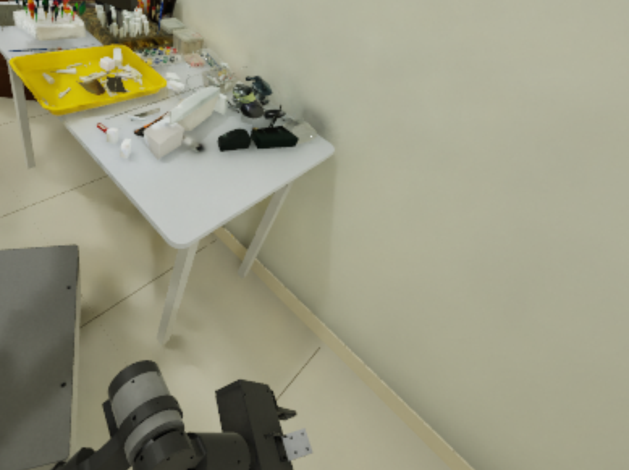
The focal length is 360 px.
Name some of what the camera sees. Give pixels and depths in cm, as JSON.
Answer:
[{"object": "yellow plastic tray", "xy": [34, 65], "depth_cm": 73.1}, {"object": "white foam stand", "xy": [47, 28], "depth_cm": 81.1}, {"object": "large white foam block", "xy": [191, 115], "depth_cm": 81.9}]

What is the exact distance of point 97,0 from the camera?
0.77 m

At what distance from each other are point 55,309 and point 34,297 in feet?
0.22

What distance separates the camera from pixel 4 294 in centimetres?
80.8

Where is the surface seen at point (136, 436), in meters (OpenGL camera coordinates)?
(-0.185, -0.185, -0.348)

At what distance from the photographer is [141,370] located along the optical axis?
1.269 ft

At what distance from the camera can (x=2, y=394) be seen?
28.42 inches

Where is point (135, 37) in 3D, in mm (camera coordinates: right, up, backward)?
(-619, 652, -950)

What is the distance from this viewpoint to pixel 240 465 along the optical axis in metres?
0.44

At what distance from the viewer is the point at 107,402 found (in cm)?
39.1

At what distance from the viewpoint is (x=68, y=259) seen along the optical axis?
3.087 ft

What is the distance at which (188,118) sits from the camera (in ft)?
2.69
